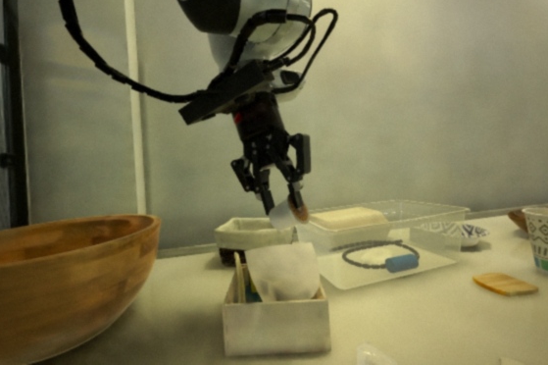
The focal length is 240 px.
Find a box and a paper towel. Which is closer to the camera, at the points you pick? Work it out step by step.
Box: pixel (263, 334), depth ≈ 30.2 cm
Paper towel: pixel (279, 271), depth ≈ 39.0 cm
Compare the depths: 30.2 < 39.0
Closer to the camera: box
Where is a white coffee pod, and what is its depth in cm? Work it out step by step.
Position in the image: (281, 216)
Edge pixels: (268, 216), (306, 206)
Size in pixels = √((306 - 268)² + (216 - 206)²) = 39 px
Real size ≈ 6.1 cm
Depth = focal length · real size / size in pixels = 240 · 6.1 / 39 = 37.5 cm
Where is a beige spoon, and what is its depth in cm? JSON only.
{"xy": [242, 298], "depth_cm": 36.0}
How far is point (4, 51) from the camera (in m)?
0.555
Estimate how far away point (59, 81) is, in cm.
62.2
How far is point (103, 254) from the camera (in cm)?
30.7
